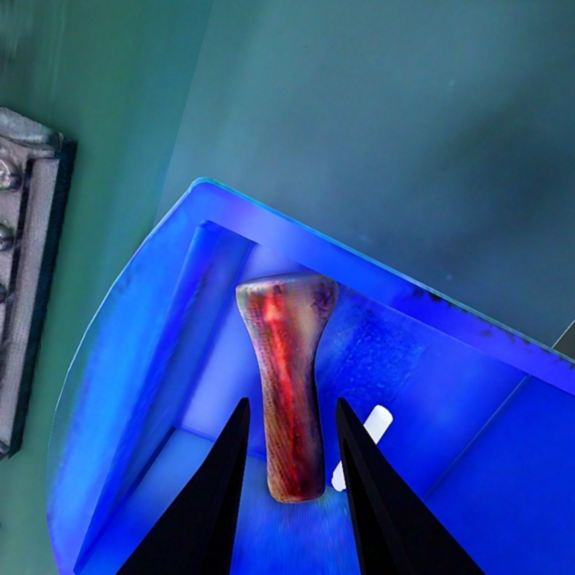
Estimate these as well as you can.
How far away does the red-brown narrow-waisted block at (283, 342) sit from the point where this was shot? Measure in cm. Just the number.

10.1

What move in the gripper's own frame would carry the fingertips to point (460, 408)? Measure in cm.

right by 10.6, down by 2.8, forward by 1.5

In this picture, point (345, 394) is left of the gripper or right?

right

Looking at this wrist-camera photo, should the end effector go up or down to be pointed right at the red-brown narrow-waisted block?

up

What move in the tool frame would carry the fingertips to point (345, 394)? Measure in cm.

right by 3.3, down by 1.9, forward by 1.8

